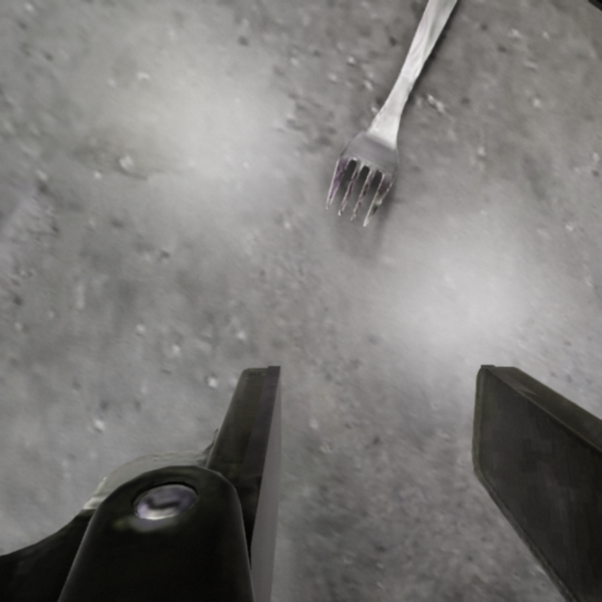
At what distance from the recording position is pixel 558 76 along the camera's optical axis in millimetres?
179

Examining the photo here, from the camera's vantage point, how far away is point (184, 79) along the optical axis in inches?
6.91

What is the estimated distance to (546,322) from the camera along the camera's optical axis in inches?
7.01

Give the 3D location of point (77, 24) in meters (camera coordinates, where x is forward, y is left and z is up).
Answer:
(0.175, 0.095, 0.117)

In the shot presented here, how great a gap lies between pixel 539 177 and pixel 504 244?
0.033 m

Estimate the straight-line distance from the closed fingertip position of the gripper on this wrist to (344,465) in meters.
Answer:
0.106

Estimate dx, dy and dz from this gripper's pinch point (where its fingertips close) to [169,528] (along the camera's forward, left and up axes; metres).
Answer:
(-0.051, 0.024, 0.005)

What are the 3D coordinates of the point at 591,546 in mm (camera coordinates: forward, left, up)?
(48, -34, -28)

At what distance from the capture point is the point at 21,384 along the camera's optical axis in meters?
0.173

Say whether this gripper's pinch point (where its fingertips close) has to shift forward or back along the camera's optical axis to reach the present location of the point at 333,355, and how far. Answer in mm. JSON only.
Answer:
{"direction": "forward", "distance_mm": 95}

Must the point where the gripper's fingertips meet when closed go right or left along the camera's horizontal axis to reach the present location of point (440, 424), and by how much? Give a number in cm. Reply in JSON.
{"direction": "right", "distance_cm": 4.5}

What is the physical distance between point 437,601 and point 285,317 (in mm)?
138

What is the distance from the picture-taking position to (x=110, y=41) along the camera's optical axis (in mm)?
175

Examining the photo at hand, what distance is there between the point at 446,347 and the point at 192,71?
160 mm

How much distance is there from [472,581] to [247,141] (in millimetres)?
211

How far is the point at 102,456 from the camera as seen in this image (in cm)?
17.3

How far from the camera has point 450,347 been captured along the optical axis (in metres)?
0.177

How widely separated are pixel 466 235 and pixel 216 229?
0.107 metres

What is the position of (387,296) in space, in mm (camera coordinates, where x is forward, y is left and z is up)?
(177, -37, 2)

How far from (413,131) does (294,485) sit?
160mm

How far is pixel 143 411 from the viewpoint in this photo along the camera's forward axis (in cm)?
17.4

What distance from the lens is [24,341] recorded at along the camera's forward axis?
0.173m
